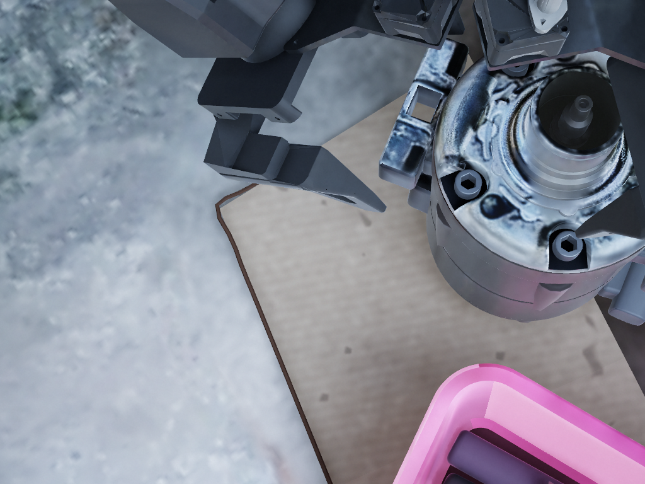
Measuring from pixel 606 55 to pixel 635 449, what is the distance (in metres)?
0.192

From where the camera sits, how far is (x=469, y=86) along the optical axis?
1.856ft

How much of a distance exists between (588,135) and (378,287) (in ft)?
0.745

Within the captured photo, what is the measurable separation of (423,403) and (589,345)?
105 millimetres

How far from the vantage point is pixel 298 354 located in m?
0.723

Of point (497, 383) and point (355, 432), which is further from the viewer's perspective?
point (355, 432)

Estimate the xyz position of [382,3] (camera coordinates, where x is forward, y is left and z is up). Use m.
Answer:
(0.469, -0.023, 0.093)

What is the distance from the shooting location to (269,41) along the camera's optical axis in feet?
1.718

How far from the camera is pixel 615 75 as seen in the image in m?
0.446

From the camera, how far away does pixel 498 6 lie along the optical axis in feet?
1.280

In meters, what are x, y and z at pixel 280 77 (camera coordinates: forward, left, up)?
(0.521, 0.018, 0.072)

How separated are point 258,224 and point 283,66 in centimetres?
23.1

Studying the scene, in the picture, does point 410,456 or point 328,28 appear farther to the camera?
point 410,456

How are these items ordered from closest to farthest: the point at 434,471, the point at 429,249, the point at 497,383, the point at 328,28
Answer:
the point at 328,28, the point at 497,383, the point at 434,471, the point at 429,249

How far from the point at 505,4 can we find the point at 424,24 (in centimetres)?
7.5

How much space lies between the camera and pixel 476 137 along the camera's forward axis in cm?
55.9

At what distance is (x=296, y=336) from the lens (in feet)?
2.380

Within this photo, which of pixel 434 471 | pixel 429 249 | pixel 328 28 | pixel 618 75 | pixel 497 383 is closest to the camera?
pixel 618 75

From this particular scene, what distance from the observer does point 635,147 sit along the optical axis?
0.440 m

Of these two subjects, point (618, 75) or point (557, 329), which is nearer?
point (618, 75)

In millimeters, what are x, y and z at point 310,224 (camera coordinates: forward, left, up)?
(741, 7, 11)

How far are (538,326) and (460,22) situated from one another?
0.674 ft

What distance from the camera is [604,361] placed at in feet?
2.330
